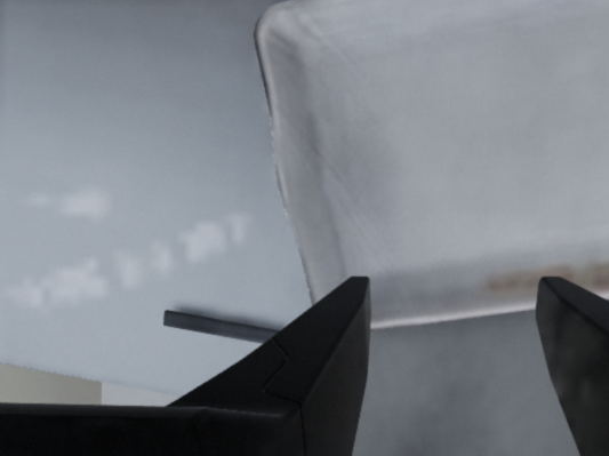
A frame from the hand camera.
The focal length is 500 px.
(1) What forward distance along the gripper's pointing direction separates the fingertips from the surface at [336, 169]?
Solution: 4.1 inches
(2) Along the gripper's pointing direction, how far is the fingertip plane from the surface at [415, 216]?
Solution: 4.0 inches
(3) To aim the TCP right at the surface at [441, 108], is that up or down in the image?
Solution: Up
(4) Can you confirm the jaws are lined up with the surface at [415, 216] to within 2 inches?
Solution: Yes
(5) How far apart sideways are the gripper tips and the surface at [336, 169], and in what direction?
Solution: Left by 1.5 inches
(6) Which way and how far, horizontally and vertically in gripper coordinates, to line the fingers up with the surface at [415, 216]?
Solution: Left by 0.2 inches, down by 0.8 inches
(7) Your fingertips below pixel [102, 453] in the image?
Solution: No
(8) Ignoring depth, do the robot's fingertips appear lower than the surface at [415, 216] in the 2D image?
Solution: Yes
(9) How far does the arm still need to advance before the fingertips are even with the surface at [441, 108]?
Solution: 4.2 inches
